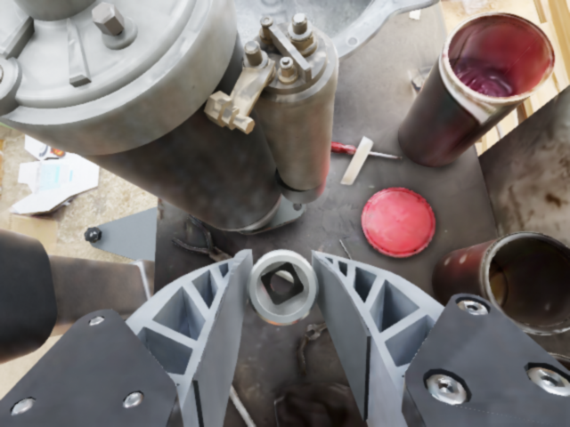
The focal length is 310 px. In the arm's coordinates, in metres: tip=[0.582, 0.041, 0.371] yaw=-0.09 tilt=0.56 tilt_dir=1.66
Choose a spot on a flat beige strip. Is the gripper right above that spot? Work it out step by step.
Flat beige strip: at (360, 156)
Spot straight below the gripper: (306, 282)
Offset right in the picture ≈ 0.102 m
Offset up in the picture ≈ 0.195 m
Picture right, in the arm's axes = (cos(yaw), sin(yaw)) = (cos(-0.09), sin(-0.09)) = (0.996, -0.090)
Picture up, in the arm's axes = (-sin(yaw), cos(yaw)) = (0.090, 0.996)
Move = offset right × picture right + offset up × picture up = 0.102 × (0.996, -0.090) + 0.195 × (0.090, 0.996) = (0.119, 0.185) m
Target = tip + move = (0.582, 0.041) + (0.119, 0.185) = (0.701, 0.226) m
Length of the move = √(0.119² + 0.185²) = 0.220 m
Lined up (within 0.02 m)? 0.220 ≥ 0.02, so no
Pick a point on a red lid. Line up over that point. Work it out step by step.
Red lid: at (404, 213)
Spot straight below the gripper: (306, 282)
Offset right in the picture ≈ 0.159 m
Offset up in the picture ≈ 0.096 m
Picture right, in the arm's axes = (cos(yaw), sin(yaw)) = (cos(-0.09), sin(-0.09)) = (0.996, -0.090)
Picture up, in the arm's axes = (-sin(yaw), cos(yaw)) = (0.090, 0.996)
Move = offset right × picture right + offset up × picture up = 0.159 × (0.996, -0.090) + 0.096 × (0.090, 0.996) = (0.167, 0.081) m
Target = tip + move = (0.582, 0.041) + (0.167, 0.081) = (0.749, 0.122) m
Length of the move = √(0.167² + 0.081²) = 0.186 m
Lined up before moving (within 0.02 m)? 0.186 ≥ 0.02, so no
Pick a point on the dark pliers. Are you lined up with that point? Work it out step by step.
Dark pliers: at (212, 251)
Spot straight below the gripper: (306, 282)
Offset right in the picture ≈ -0.147 m
Offset up in the picture ≈ 0.056 m
Picture right, in the arm's axes = (cos(yaw), sin(yaw)) = (cos(-0.09), sin(-0.09)) = (0.996, -0.090)
Picture up, in the arm's axes = (-sin(yaw), cos(yaw)) = (0.090, 0.996)
Move = offset right × picture right + offset up × picture up = -0.147 × (0.996, -0.090) + 0.056 × (0.090, 0.996) = (-0.141, 0.069) m
Target = tip + move = (0.582, 0.041) + (-0.141, 0.069) = (0.441, 0.110) m
Length of the move = √((-0.141)² + 0.069²) = 0.157 m
Lined up (within 0.02 m)? 0.157 ≥ 0.02, so no
